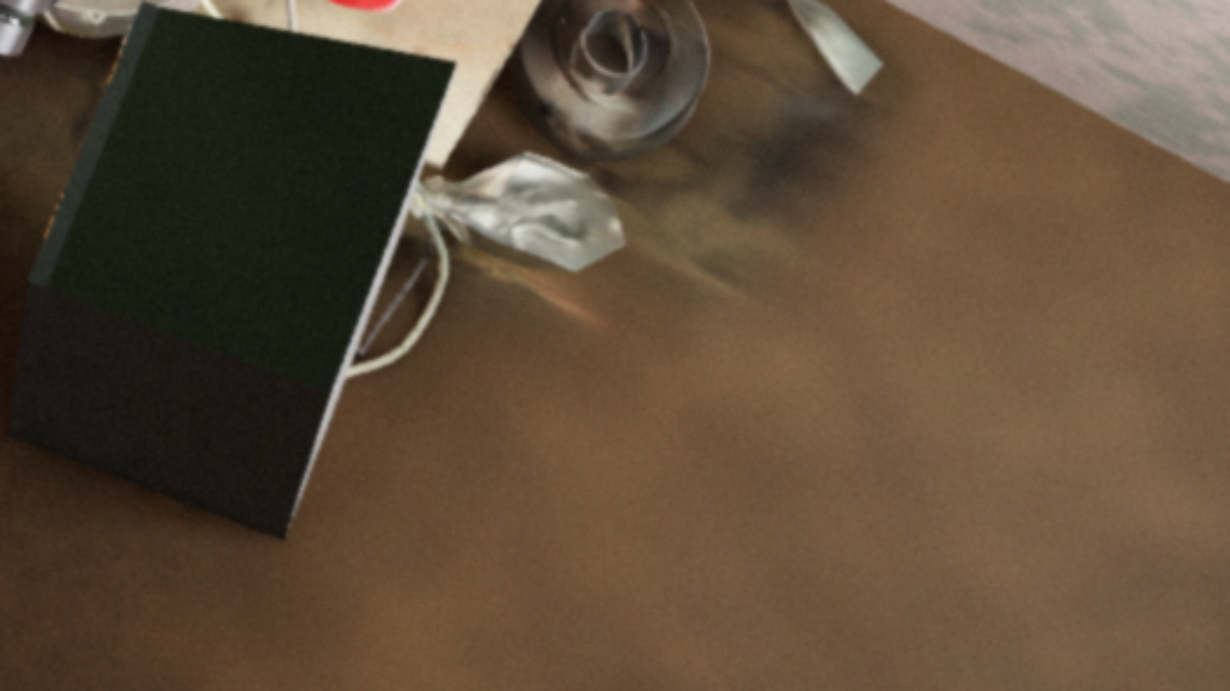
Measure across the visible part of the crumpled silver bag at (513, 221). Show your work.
Real size ≈ 13.2 cm
Endpoints: (457, 237), (606, 196)
Size in pixels = √((606 - 457)² + (237 - 196)²) = 155 px
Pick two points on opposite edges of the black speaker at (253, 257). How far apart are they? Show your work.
Real size ≈ 25.5 cm
Endpoints: (65, 186), (374, 303)
Size in pixels = √((374 - 65)² + (303 - 186)²) = 330 px
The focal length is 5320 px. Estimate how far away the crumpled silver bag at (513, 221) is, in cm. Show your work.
Depth = focal length · real size / size in pixels = 5320 · 13.2 / 155 = 453.1 cm
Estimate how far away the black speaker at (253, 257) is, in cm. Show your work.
Depth = focal length · real size / size in pixels = 5320 · 25.5 / 330 = 411.1 cm
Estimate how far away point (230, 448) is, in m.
4.277
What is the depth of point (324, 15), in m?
4.522
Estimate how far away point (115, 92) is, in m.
4.143
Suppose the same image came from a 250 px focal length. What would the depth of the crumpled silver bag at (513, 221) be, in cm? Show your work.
Depth = focal length · real size / size in pixels = 250 · 13.2 / 155 = 21.3 cm
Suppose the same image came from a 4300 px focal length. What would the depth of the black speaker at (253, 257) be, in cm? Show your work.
Depth = focal length · real size / size in pixels = 4300 · 25.5 / 330 = 332.3 cm
